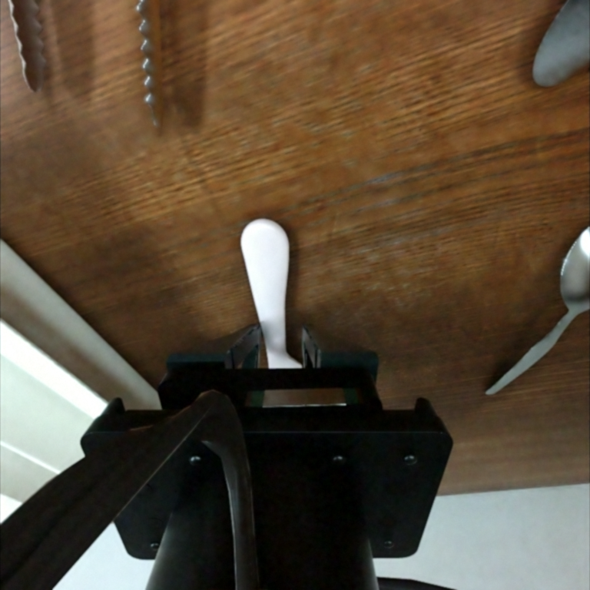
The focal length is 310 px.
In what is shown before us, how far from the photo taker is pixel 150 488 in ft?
0.300

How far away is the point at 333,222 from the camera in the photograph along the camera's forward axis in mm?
142

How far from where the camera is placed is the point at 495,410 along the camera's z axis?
0.247m

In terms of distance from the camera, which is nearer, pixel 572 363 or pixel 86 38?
pixel 86 38

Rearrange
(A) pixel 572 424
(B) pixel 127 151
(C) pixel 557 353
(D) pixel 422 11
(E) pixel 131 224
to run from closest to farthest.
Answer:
1. (D) pixel 422 11
2. (B) pixel 127 151
3. (E) pixel 131 224
4. (C) pixel 557 353
5. (A) pixel 572 424

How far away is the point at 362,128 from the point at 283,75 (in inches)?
1.33

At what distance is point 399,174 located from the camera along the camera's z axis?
128mm

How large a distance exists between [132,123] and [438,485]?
6.37 inches

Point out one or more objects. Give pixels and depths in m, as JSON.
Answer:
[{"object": "small silver spoon", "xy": [578, 257], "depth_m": 0.141}, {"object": "pale pink plastic knife", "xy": [264, 270], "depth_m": 0.150}]

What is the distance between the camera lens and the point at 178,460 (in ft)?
0.285

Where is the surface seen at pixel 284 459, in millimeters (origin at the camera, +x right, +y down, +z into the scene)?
(-3, 43, 80)

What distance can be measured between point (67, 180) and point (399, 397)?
24.1 cm

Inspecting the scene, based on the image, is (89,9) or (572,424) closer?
(89,9)

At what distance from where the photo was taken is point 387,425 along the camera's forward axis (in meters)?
0.084

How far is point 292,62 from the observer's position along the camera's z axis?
0.104m

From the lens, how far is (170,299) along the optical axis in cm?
17.5

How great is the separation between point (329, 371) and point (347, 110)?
94mm

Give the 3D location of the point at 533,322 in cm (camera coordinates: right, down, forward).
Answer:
(14.0, 1.6, 18.2)
